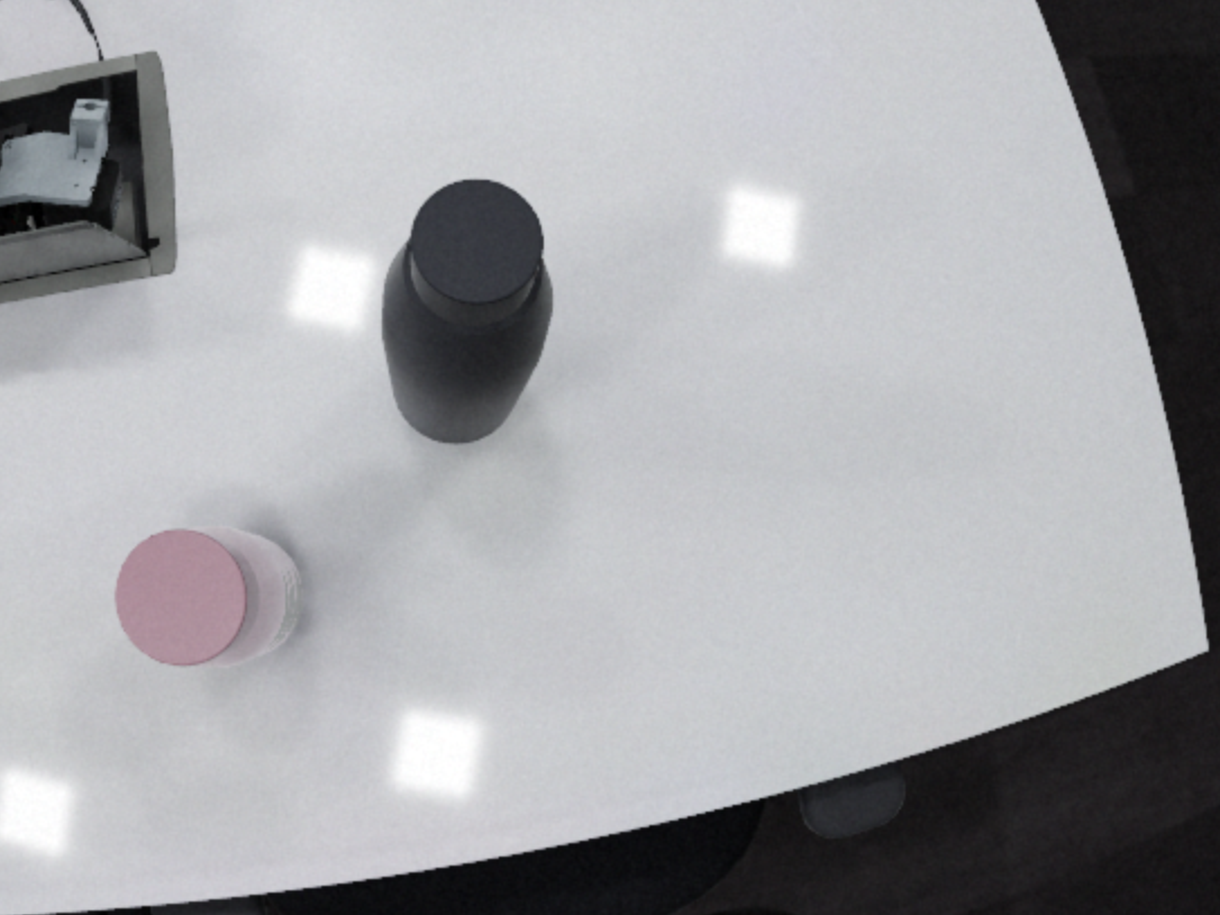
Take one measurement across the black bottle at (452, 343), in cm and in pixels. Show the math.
True size ≈ 6.6 cm
Endpoints: (382, 332), (538, 358)
Apparent size = √((538 − 382)² + (358 − 332)²) = 158 px
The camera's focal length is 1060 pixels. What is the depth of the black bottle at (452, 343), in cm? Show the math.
Depth = focal length × true size ÷ apparent size = 1060 × 6.6 ÷ 158 = 44.3 cm
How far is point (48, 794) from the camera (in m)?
0.547
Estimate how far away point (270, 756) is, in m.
0.562
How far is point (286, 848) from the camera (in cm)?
55.2
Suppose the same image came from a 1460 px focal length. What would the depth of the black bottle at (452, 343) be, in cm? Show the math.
Depth = focal length × true size ÷ apparent size = 1460 × 6.6 ÷ 158 = 61.0 cm
